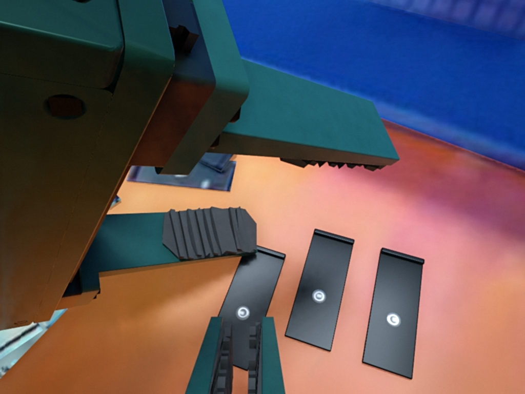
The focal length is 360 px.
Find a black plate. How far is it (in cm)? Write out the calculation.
Pixel: (319, 288)
Edges: (307, 344), (338, 235)
Apparent span = √((338 − 307)² + (344 − 235)²) = 113 px
Physical span ≈ 5.7 cm
Depth = focal length × physical span ÷ apparent span = 360 × 5.7 ÷ 113 = 18.2 cm
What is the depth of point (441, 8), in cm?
28.2
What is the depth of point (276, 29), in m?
0.271
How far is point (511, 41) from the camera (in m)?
0.267
